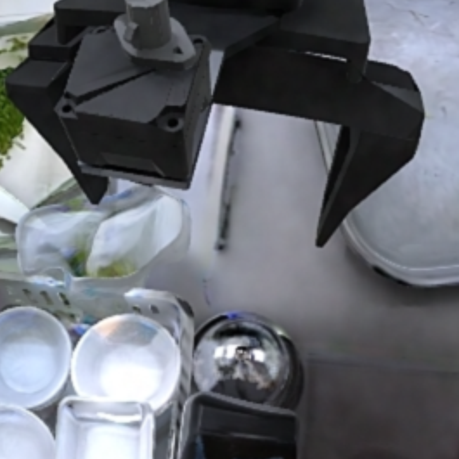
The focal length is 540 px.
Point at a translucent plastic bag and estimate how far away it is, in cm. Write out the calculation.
Pixel: (97, 246)
Edges: (22, 274), (190, 234)
Size in pixels = sqrt((190 - 22)^2 + (274 - 234)^2) = 173 px
Physical size ≈ 11.2 cm
Depth = focal length * physical size / size in pixels = 540 * 11.2 / 173 = 35.0 cm
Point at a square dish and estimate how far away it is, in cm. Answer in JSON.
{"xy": [106, 451], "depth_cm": 32.9}
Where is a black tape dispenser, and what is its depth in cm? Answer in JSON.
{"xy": [245, 458], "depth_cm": 27.3}
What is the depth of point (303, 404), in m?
0.357
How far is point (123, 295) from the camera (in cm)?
36.0
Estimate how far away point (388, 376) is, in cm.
35.7
